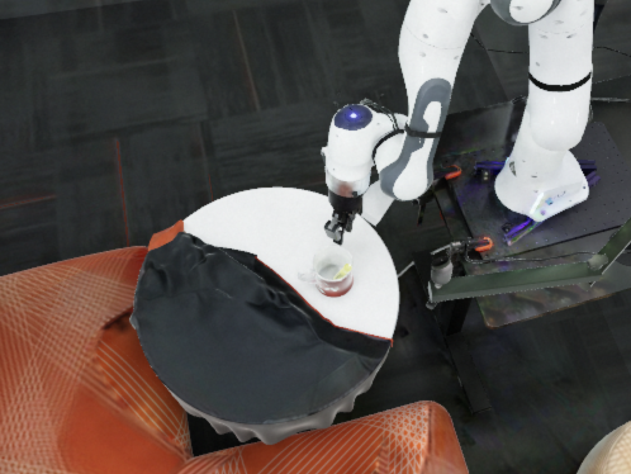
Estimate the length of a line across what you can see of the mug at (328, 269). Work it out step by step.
True size ≈ 12.0 cm
Endpoints: (314, 256), (350, 290)
Size in pixels = √((350 − 314)² + (290 − 256)²) = 50 px
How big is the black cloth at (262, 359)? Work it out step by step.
True size ≈ 56.9 cm
Endpoints: (138, 282), (346, 411)
Size in pixels = √((346 − 138)² + (411 − 282)²) = 245 px
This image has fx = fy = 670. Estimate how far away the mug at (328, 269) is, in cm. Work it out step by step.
Distance = focal length × true size ÷ size in pixels = 670 × 12.0 ÷ 50 = 160.8 cm
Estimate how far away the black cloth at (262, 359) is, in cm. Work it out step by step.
Distance = focal length × true size ÷ size in pixels = 670 × 56.9 ÷ 245 = 155.6 cm
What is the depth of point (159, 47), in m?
2.846
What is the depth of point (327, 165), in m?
1.306
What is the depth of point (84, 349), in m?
1.752
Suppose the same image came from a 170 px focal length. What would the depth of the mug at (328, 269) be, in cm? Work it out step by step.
Distance = focal length × true size ÷ size in pixels = 170 × 12.0 ÷ 50 = 40.8 cm
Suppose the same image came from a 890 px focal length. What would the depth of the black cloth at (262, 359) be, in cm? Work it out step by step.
Distance = focal length × true size ÷ size in pixels = 890 × 56.9 ÷ 245 = 206.7 cm
